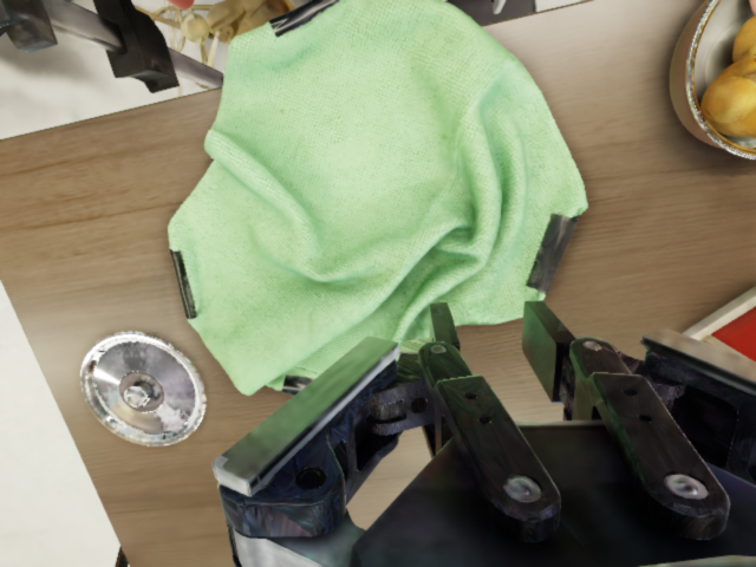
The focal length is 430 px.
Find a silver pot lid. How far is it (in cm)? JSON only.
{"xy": [167, 388], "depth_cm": 32.1}
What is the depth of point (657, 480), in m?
0.07
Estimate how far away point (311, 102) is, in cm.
25.4
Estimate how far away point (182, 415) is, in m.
0.33
